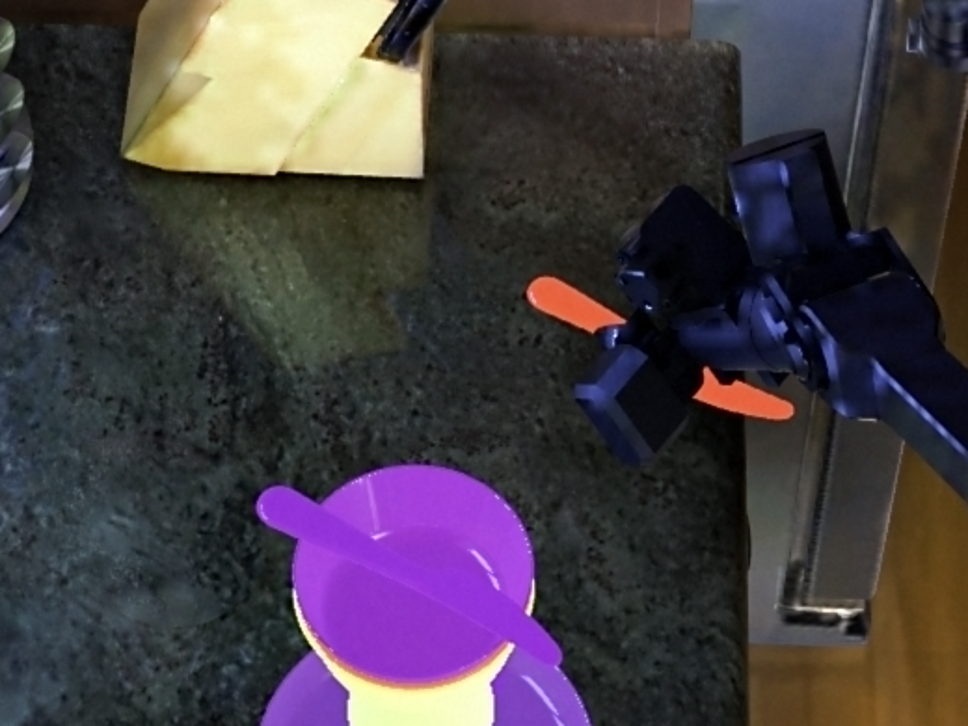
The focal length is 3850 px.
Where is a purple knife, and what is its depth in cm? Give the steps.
Position in the image: (505, 618)
Opposite edges: (262, 495), (556, 643)
Span in pixels = √((556 - 262)² + (643 - 495)²) = 329 px
Actual span ≈ 16.6 cm
Depth = focal length · actual span / span in pixels = 3850 · 16.6 / 329 = 194.3 cm
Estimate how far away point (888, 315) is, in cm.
201.3
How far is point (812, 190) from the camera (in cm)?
206.1
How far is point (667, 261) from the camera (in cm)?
212.8
